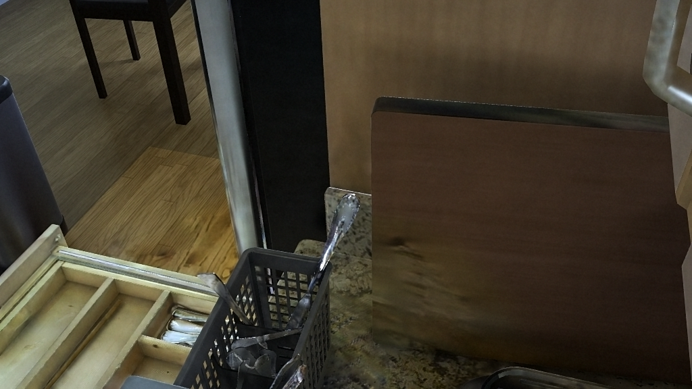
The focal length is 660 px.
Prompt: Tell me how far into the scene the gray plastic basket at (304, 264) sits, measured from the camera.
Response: In this image, the depth of the gray plastic basket at (304, 264) is roughly 69.2cm.

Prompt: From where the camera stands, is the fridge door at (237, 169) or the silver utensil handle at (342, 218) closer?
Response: Comparing how far the fridge door at (237, 169) and the silver utensil handle at (342, 218) are from the camera, the nearer is the silver utensil handle.

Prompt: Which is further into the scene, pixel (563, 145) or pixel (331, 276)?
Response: Measured from the camera, the farther of pixel (563, 145) and pixel (331, 276) is pixel (331, 276).

